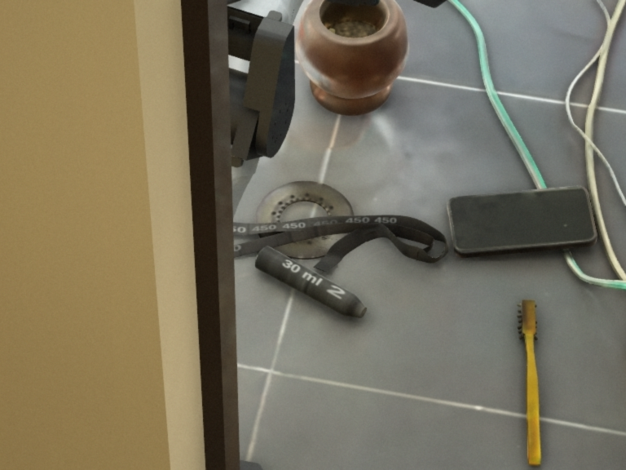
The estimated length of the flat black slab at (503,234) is 14cm.
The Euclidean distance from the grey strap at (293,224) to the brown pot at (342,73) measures 17cm.
